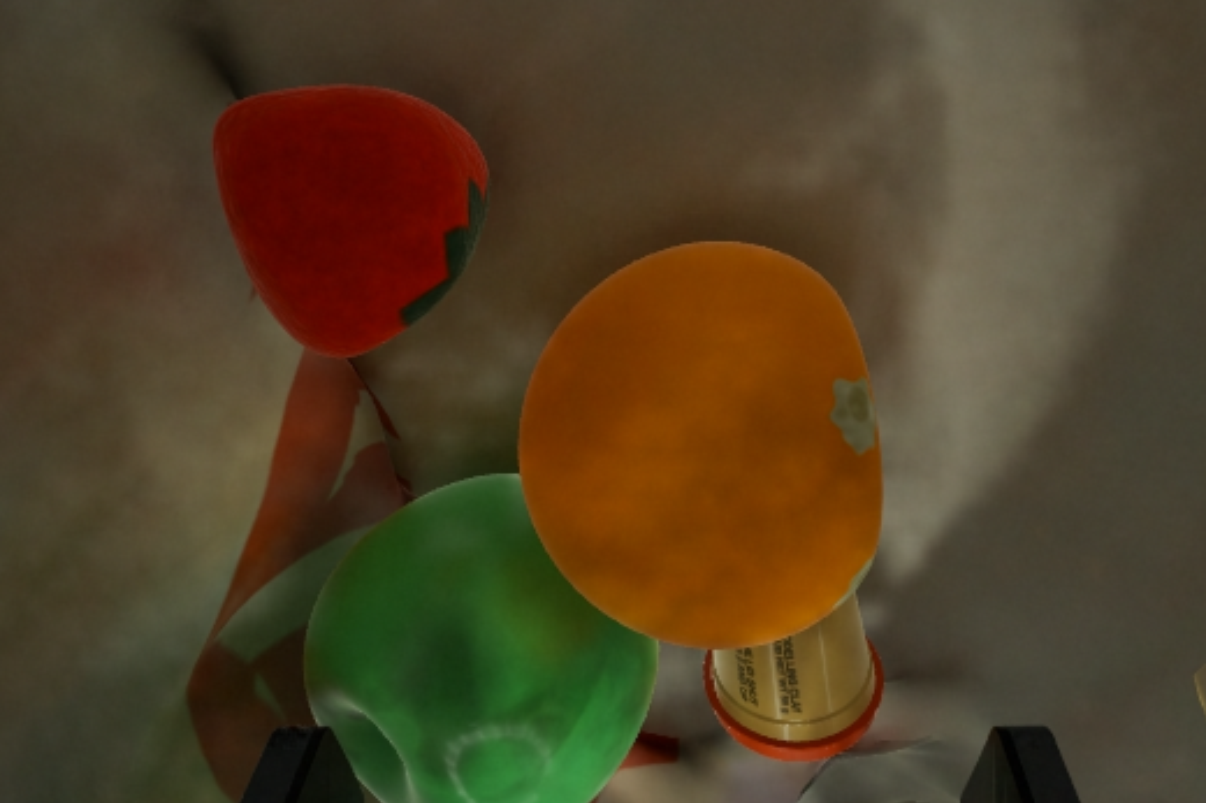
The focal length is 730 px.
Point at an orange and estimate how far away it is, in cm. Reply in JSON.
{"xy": [676, 456], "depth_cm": 10.7}
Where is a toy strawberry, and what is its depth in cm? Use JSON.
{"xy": [332, 200], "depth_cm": 10.2}
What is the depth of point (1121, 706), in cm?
22.6
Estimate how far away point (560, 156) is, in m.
0.149
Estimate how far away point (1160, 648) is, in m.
0.213
